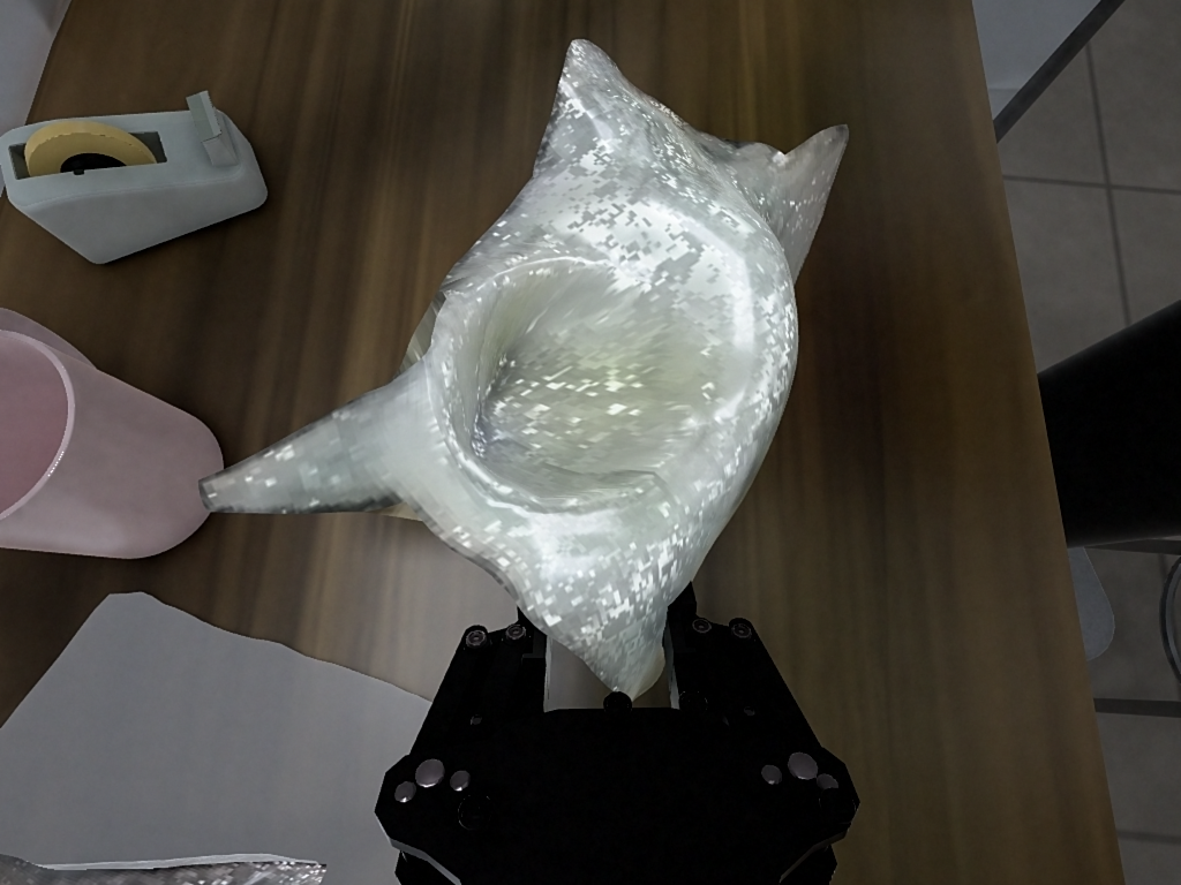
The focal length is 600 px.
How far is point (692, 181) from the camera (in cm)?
16.4
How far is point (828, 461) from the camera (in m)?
0.32
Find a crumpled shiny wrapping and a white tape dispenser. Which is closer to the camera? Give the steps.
Crumpled shiny wrapping: pixel (531, 441), depth ≈ 18.4 cm
White tape dispenser: pixel (112, 160), depth ≈ 31.2 cm
Depths: 18.4 < 31.2
Closer to the camera: crumpled shiny wrapping
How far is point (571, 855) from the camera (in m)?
0.10
